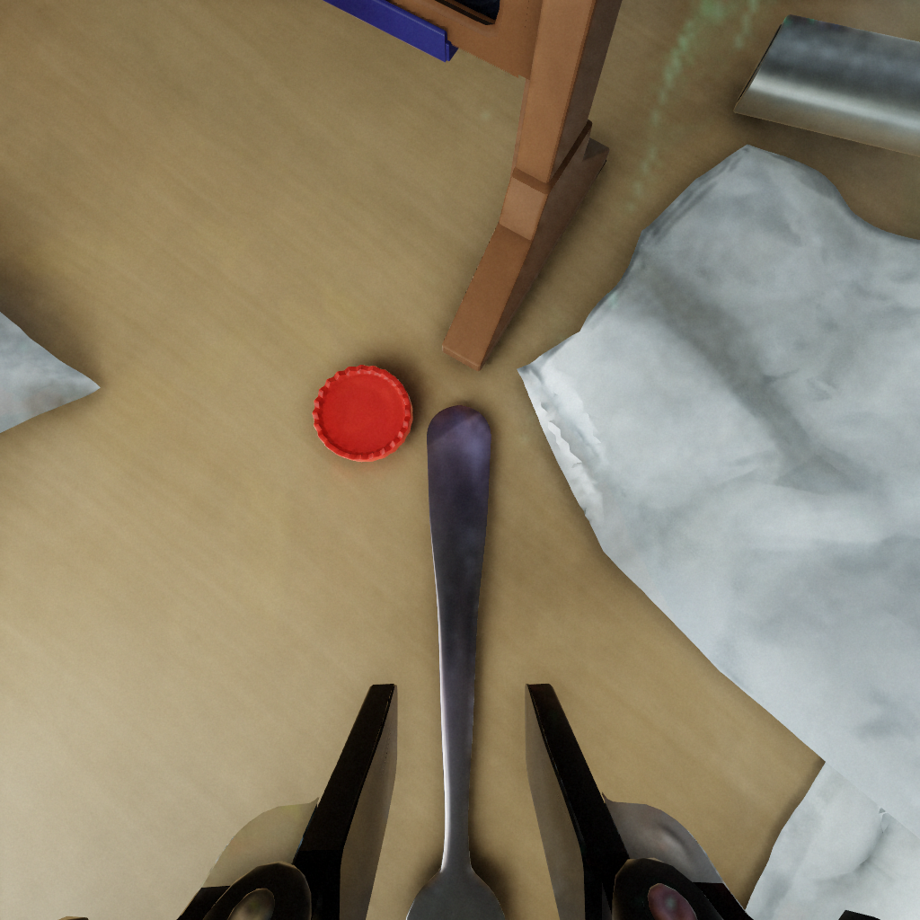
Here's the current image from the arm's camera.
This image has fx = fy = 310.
> Which way is the red disc from the hand, and how far along each of the hand's axes, in millimeters? Number only. Count right and up and forward as positive.
[-26, 81, 21]
> What's the end-effector-frame vertical offset between the gripper's line and the spot at pixel x=765, y=592, in millimeters? Number only. Count up as positive.
26
> Need to know: does aligning with the spot at pixel x=765, y=592 require a leftward move of the jaws? Write 1 for yes and 0 for no.
0
> How far in front of the tool tip does the spot at pixel x=765, y=592 sit along the tool axis, ignoring sideways offset, in millimeters? Number only.
17
